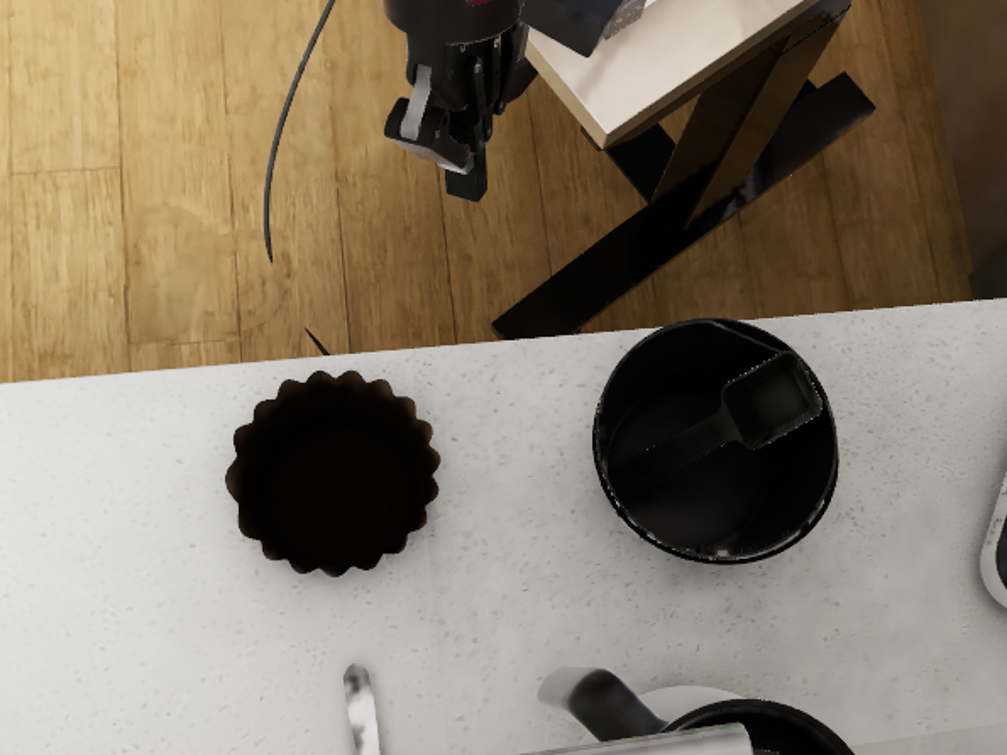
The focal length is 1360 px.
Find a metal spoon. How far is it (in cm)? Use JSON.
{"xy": [368, 747], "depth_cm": 77.4}
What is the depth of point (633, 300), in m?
1.86
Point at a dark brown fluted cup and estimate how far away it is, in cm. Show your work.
Pixel: (373, 462)
Edge pixels: (235, 500), (429, 446)
Size in pixels = sqrt((429 - 235)**2 + (500 - 446)**2) = 201 px
Physical size ~ 11.3 cm
Depth = focal length * physical size / size in pixels = 1360 * 11.3 / 201 = 76.5 cm
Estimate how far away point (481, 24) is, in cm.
67.2
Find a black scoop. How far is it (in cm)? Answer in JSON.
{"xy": [782, 403], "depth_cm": 79.4}
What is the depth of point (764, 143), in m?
1.61
